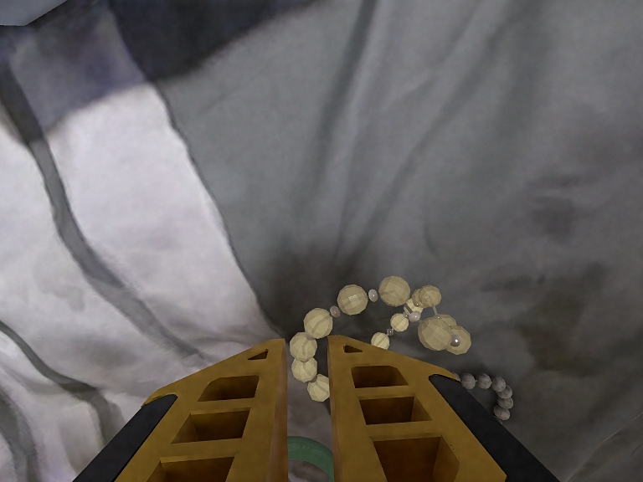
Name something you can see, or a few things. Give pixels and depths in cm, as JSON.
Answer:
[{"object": "yellow bead bracelet", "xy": [438, 334], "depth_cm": 6.9}, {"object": "grey bead bracelet", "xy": [502, 402], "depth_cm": 17.6}]

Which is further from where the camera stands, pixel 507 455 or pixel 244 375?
pixel 244 375

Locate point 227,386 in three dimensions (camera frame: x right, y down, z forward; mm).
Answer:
(-21, 33, 68)

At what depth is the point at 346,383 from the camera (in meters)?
0.06

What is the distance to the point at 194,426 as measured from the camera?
5.6 centimetres

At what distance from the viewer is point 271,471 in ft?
0.15

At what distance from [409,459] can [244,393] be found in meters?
0.04

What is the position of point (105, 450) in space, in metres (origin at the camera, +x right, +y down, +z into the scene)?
(-0.032, 0.032, 0.046)

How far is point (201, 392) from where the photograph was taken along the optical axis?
61mm

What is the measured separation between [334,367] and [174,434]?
33 mm

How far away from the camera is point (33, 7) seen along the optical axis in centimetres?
10.8

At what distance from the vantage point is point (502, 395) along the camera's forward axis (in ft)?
0.57

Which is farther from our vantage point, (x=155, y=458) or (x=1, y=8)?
(x=1, y=8)

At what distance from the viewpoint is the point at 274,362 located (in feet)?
0.24

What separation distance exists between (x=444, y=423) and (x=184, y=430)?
0.04 meters

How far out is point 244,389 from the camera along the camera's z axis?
6.9 cm

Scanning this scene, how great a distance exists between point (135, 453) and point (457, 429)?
49 millimetres

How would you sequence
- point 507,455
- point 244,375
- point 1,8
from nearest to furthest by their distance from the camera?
1. point 507,455
2. point 244,375
3. point 1,8
